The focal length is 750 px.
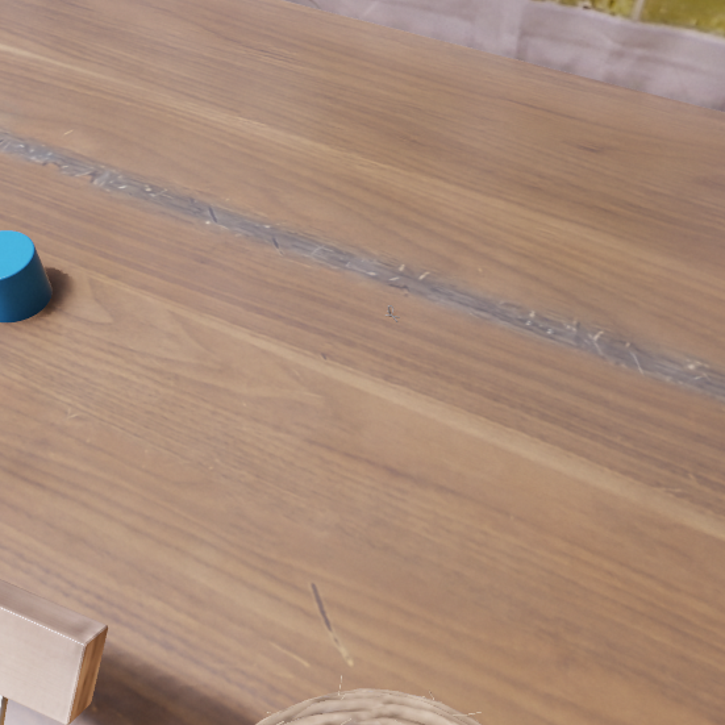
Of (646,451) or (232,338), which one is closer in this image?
(646,451)

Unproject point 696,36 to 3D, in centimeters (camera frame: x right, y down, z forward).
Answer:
(23.2, -22.6, 53.2)

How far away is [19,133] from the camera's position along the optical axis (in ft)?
1.718

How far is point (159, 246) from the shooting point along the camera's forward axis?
1.486 feet

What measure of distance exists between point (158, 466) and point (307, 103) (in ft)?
1.037

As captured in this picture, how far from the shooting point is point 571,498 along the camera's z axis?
1.151ft

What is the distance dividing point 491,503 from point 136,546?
16.2 centimetres

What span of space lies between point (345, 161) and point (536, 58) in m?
0.199

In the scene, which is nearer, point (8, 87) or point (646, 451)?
point (646, 451)

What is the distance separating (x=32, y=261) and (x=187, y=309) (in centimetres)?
8.5

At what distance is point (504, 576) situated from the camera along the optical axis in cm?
32.6

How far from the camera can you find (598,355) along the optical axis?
40.6 cm

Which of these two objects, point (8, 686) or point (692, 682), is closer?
point (8, 686)

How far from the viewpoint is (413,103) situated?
1.825 ft

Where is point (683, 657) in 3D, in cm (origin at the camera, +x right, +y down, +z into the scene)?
(13.0, 11.9, 30.6)

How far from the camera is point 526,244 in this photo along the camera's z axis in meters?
0.461

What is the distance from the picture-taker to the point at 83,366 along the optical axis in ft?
1.290
